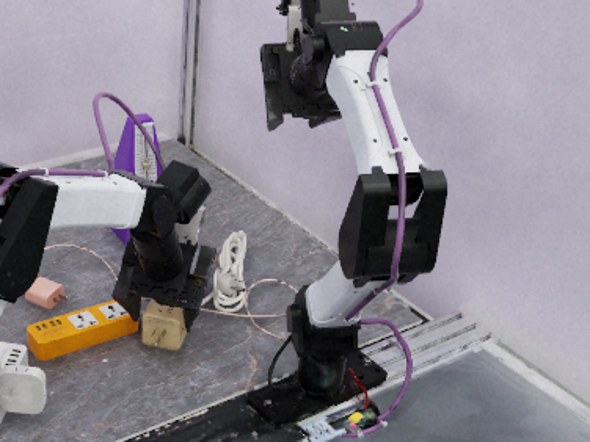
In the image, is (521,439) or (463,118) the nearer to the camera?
(521,439)

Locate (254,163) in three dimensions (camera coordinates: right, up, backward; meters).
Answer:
(-0.076, 0.107, -1.955)

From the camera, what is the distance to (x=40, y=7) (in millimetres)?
1779

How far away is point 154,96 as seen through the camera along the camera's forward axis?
2.02 meters

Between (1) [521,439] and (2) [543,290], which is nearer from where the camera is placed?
(1) [521,439]

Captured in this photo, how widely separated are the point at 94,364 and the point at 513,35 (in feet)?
2.35

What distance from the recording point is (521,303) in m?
1.52

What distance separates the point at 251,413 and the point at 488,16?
0.62 metres

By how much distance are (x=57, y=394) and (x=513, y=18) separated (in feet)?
2.56

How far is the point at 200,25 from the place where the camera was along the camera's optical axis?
1966 mm

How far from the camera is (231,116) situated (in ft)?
6.49

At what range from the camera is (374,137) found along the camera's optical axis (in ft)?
3.63

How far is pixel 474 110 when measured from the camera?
4.917ft

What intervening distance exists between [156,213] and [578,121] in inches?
21.86

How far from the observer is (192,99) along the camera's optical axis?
2046 millimetres

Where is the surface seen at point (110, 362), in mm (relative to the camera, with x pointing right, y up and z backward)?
(-256, -197, -1416)
